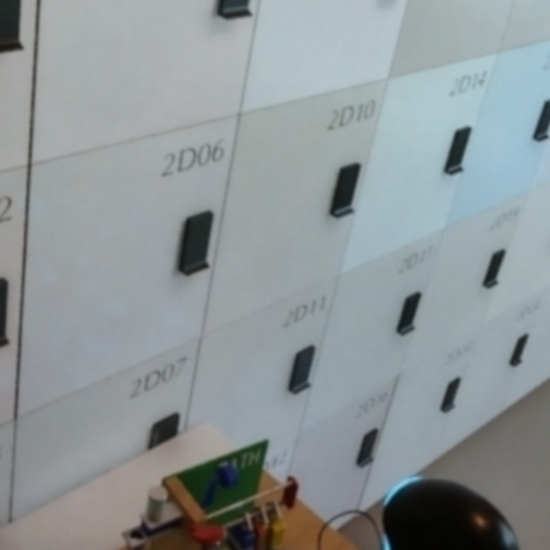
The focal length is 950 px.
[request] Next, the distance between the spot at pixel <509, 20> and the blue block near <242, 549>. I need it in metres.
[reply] 1.19m
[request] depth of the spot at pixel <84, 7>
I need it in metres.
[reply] 1.16m
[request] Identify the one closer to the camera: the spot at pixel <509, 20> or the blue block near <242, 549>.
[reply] The blue block near <242, 549>
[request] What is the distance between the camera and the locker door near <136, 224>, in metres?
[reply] 1.43m
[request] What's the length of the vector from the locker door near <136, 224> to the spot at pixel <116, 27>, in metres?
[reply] 0.33m
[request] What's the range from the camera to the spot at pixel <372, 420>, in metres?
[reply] 2.48m
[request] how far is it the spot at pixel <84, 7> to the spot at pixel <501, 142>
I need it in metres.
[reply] 1.30m
